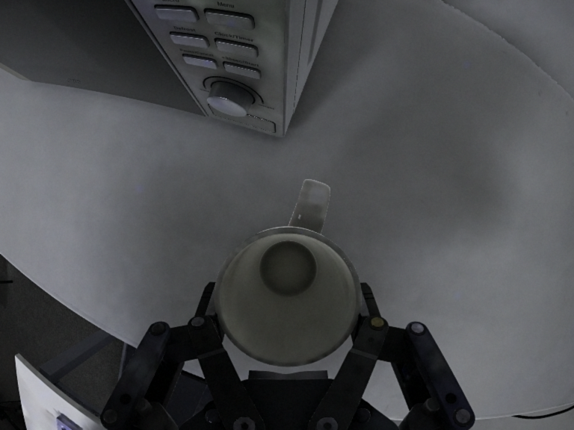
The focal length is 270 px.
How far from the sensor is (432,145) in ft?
0.866

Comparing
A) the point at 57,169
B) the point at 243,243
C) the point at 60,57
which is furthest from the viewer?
the point at 57,169

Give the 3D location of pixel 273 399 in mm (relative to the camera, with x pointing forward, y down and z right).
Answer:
(80, 64, -5)

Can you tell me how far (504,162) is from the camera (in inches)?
10.44

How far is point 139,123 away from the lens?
10.26 inches

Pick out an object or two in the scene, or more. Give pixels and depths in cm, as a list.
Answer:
- white mug (311, 316): 17.2 cm

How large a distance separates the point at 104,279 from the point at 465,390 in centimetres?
47.3

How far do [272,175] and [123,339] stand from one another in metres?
0.252

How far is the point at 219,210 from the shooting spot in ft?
0.850

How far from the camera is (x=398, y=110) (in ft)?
0.868

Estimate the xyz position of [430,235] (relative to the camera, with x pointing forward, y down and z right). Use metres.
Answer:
(0.261, 0.022, 0.152)

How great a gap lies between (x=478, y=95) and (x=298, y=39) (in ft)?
0.951

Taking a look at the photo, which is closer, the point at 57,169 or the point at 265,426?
the point at 265,426

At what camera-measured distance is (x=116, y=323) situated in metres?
0.253

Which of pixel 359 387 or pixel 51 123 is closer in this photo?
pixel 359 387

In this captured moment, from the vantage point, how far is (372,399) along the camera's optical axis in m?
0.255

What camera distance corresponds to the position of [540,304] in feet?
0.854

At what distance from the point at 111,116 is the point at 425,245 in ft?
1.251
